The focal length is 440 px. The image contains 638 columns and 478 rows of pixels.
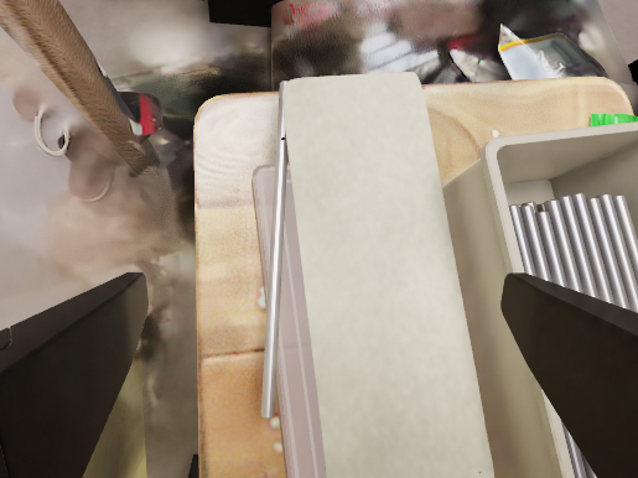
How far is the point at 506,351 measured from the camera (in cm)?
26.0

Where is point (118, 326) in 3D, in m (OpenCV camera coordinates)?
(-0.041, 0.018, 0.090)

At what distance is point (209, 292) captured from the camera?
0.942 ft

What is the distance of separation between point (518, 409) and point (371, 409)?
78 mm

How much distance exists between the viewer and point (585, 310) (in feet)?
0.291

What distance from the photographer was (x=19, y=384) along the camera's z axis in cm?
6.2

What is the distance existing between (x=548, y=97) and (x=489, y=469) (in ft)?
0.861

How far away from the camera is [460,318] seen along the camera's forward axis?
0.902 ft

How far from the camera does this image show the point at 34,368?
0.065m

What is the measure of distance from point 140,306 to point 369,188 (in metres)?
0.191

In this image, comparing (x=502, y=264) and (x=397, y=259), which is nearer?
(x=502, y=264)

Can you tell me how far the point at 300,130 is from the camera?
26.9 cm

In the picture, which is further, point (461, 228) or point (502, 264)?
point (461, 228)

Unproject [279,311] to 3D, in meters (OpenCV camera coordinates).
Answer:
(-0.024, 0.042, 0.267)

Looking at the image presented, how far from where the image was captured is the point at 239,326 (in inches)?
11.37

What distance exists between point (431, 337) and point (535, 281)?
173 mm

